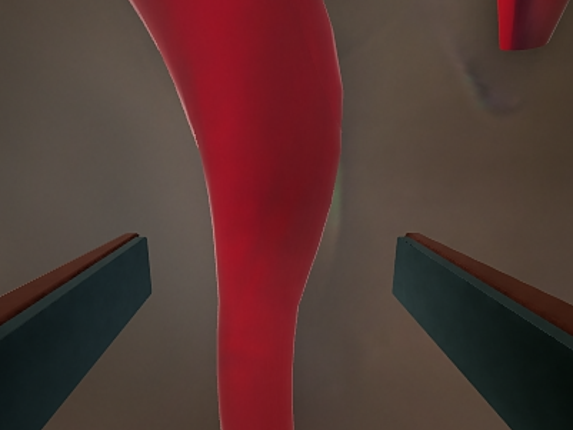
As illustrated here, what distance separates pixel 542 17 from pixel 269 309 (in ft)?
0.555

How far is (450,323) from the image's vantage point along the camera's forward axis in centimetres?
6.9

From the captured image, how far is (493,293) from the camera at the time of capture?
2.32 inches

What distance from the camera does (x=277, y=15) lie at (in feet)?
0.346

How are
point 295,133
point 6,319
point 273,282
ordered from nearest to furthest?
point 6,319 → point 295,133 → point 273,282

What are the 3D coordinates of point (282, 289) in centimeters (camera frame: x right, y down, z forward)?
(-0.4, 3.5, 14.0)

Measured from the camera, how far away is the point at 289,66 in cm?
10.8

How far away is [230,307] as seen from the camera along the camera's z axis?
0.147 metres

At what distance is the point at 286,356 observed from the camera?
0.159 metres

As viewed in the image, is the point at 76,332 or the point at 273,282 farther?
the point at 273,282

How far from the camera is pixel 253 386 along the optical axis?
0.152m

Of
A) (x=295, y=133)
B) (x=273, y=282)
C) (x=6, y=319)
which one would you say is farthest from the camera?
(x=273, y=282)

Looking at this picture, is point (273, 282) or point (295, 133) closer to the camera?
point (295, 133)

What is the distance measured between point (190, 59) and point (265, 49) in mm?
29

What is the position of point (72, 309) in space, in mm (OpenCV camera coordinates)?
(-42, 18, 54)

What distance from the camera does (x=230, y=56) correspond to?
10.5 centimetres

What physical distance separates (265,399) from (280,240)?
89mm

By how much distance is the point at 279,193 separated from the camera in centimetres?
11.9

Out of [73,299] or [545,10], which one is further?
[545,10]

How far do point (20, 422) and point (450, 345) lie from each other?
0.081 meters

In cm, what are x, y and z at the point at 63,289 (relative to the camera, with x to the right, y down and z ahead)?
(-4.4, 1.5, 5.4)

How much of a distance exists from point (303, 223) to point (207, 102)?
61 mm

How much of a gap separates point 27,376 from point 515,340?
7.8 centimetres
